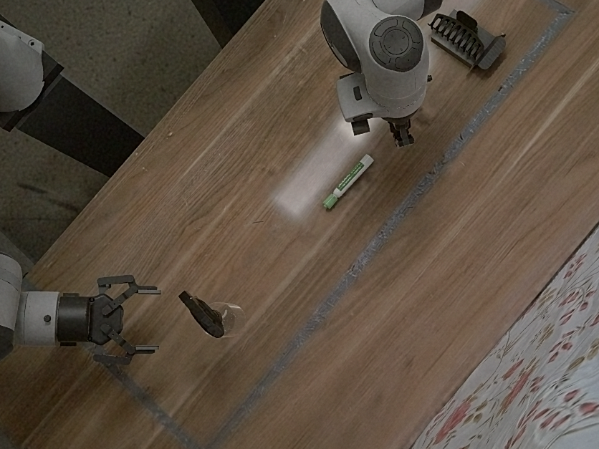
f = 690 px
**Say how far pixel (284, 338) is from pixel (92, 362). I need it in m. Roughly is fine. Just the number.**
0.4

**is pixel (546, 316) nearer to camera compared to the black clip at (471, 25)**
Yes.

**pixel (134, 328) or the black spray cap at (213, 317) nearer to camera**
black spray cap at (213, 317)

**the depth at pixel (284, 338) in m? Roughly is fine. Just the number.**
1.2

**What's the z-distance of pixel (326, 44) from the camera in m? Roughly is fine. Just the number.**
1.3

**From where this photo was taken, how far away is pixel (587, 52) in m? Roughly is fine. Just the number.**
1.2

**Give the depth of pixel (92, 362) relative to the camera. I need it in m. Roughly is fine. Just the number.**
1.3

